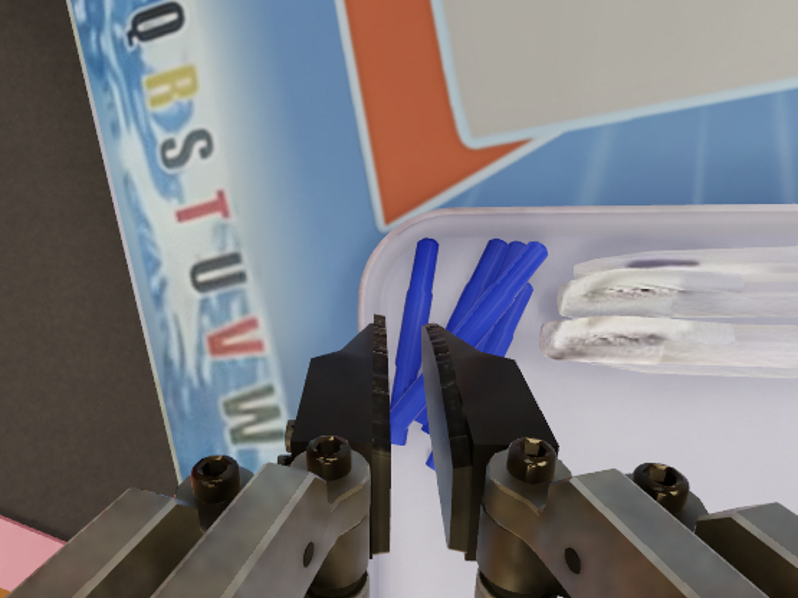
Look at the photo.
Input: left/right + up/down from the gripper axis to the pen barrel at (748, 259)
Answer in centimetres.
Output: I'd say 8 centimetres to the right and 2 centimetres up.
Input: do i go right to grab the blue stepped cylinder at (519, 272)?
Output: yes
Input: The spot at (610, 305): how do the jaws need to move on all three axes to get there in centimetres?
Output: Move the gripper 5 centimetres to the right, 0 centimetres up and 1 centimetre forward.
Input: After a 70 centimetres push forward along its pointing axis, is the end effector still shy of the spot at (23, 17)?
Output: no
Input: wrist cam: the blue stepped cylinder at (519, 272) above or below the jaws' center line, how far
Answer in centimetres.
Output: Offset is 1 centimetre up.
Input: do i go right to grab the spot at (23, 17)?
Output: no
